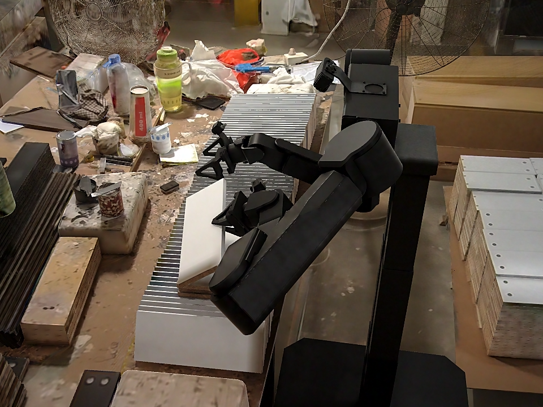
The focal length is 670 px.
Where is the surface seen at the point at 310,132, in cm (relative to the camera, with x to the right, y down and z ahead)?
(13.3, -24.1, 228.0)

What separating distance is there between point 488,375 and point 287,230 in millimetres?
1508

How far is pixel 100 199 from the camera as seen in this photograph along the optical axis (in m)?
1.821

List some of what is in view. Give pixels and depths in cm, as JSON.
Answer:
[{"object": "yellow green big bottle", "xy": [167, 88], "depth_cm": 249.4}, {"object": "white board", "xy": [197, 251], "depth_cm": 149.7}, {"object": "brown board", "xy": [43, 115], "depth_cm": 245.0}, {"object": "checkered cloth", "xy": [91, 112], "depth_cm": 245.0}]

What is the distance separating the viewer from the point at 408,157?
144.8 cm

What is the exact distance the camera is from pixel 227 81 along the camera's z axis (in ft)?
8.579

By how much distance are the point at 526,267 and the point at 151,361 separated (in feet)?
4.907

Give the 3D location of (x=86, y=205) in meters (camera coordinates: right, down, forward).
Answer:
(-0.526, 0.006, 1.892)

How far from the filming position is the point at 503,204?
108.65 inches

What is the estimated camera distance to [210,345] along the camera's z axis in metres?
1.506

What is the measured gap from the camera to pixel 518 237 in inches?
101.33

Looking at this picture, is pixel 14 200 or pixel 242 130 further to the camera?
pixel 242 130

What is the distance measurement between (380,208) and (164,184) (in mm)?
1492

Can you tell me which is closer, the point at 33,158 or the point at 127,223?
the point at 127,223

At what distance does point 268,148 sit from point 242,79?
927 millimetres

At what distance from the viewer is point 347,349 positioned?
232.3cm

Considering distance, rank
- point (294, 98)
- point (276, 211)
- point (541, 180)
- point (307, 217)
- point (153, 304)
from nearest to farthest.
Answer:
point (307, 217) → point (276, 211) → point (153, 304) → point (294, 98) → point (541, 180)

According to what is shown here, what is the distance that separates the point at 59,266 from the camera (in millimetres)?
1715
